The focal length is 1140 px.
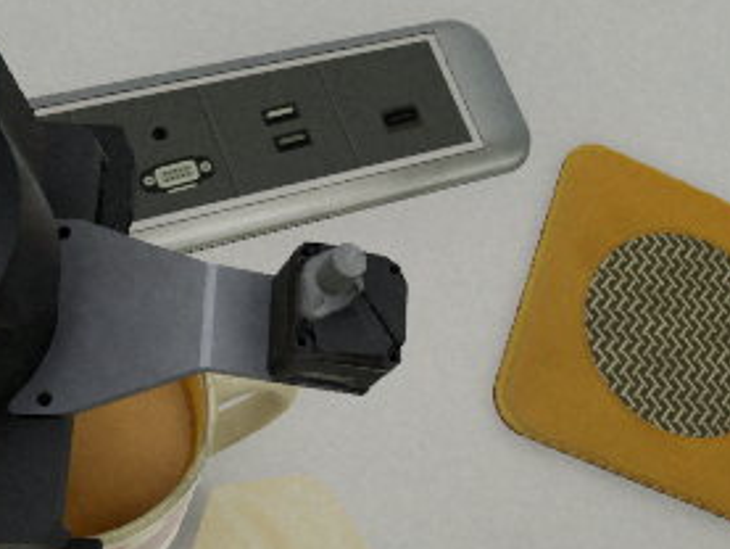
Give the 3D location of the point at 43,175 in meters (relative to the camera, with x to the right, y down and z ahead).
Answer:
(-0.075, -0.022, 0.276)

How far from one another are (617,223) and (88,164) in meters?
0.303

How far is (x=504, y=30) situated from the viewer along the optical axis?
55.5cm

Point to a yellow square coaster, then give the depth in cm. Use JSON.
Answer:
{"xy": [631, 344], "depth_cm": 49.5}

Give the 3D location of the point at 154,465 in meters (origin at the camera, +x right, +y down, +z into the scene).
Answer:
(-0.062, 0.057, 0.335)

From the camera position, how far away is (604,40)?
22.33 inches

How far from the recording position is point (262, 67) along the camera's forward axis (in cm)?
50.9

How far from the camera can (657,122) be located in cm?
55.4

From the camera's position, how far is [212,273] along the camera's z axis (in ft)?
0.853

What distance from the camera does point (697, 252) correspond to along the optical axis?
524 millimetres

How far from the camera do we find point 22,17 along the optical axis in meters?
0.498

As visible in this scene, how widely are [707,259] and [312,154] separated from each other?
18.8 centimetres

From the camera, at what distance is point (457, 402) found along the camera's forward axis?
469mm

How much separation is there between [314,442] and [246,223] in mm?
96
